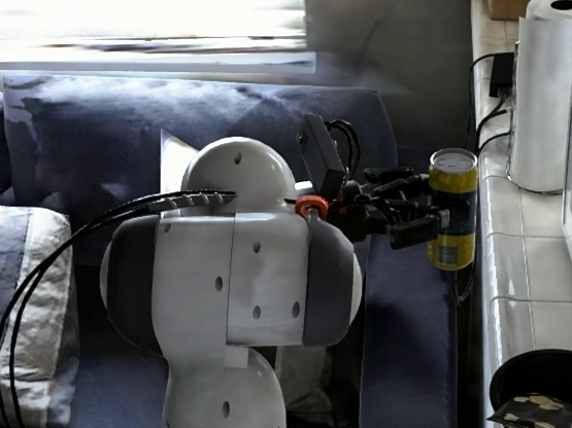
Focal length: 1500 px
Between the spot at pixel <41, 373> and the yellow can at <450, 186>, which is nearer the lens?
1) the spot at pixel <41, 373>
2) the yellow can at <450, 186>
2

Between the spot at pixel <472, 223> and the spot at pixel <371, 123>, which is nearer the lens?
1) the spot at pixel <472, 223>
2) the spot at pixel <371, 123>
1

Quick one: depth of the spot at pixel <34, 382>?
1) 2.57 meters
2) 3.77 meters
1

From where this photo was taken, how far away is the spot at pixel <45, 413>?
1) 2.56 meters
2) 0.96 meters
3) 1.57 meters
1

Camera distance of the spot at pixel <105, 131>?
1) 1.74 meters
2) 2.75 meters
2

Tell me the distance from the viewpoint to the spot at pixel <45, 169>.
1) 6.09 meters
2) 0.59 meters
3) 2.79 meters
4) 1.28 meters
3

